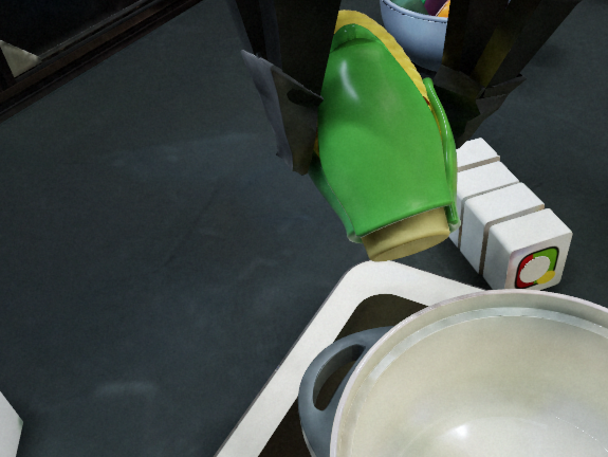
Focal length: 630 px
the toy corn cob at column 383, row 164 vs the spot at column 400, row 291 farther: spot at column 400, row 291
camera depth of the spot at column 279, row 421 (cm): 24.6
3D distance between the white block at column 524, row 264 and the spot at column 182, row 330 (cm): 17.5
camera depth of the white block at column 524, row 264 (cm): 30.3
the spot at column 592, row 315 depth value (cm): 20.0
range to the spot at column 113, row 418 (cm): 29.4
